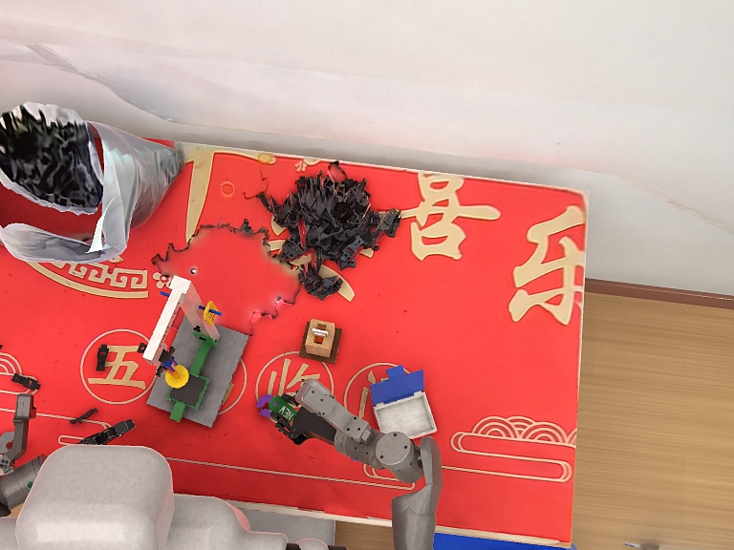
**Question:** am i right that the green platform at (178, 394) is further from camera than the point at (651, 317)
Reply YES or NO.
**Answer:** NO.

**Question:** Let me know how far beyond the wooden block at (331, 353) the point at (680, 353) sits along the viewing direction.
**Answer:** Estimated 0.84 m.

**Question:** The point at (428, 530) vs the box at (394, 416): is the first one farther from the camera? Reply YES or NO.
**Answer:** NO.

